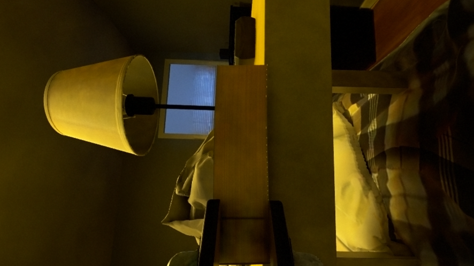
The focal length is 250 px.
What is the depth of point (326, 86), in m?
0.18
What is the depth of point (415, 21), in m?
1.60
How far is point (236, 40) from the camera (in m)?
0.29
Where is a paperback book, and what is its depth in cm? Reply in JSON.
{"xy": [245, 197], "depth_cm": 13.0}
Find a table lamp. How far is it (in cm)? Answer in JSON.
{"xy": [106, 96], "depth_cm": 47.3}
